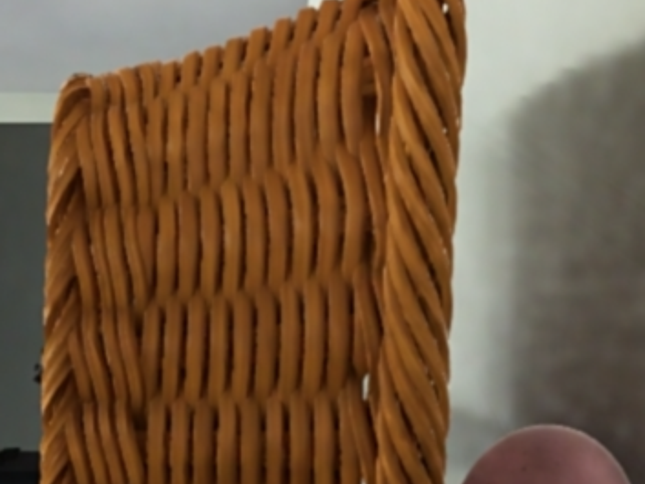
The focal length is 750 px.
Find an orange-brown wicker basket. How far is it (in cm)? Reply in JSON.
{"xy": [251, 183], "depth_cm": 16.4}
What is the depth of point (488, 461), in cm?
25.3
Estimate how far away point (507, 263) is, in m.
0.339
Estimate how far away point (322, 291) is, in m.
0.159
